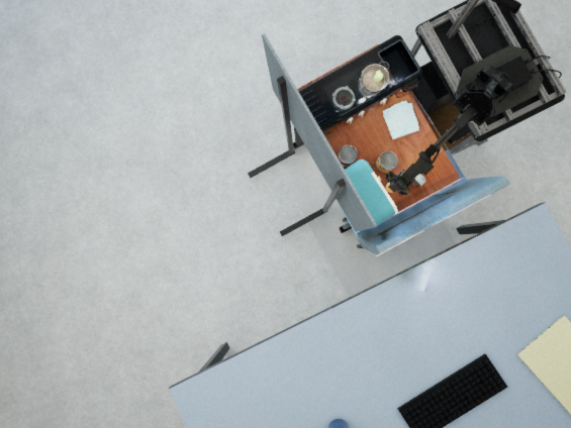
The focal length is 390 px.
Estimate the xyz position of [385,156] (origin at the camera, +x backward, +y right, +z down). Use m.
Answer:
(-1.403, 0.359, -0.204)

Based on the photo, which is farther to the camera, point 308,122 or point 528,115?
point 528,115

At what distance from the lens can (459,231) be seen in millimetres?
2072

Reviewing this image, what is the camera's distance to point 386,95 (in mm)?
1433

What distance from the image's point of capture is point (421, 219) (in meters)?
1.37

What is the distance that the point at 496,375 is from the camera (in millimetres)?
1328

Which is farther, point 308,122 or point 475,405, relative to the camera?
point 475,405

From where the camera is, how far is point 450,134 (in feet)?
3.79

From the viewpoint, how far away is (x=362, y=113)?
56.60 inches

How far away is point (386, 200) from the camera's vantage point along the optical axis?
1.29 meters

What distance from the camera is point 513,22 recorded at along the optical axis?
1474mm

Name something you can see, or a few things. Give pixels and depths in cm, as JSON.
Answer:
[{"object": "folded cloth", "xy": [396, 117], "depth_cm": 145.7}, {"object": "silver pot", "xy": [378, 86], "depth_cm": 142.1}, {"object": "computer keyboard", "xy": [472, 391], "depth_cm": 132.5}]

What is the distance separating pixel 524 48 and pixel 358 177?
2.496 feet

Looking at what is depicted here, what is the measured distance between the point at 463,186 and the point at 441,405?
0.80 m

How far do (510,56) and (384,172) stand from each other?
593mm

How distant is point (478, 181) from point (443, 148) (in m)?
0.18

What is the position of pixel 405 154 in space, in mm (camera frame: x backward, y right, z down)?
(-1449, 446, -218)

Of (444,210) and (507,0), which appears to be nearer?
(507,0)
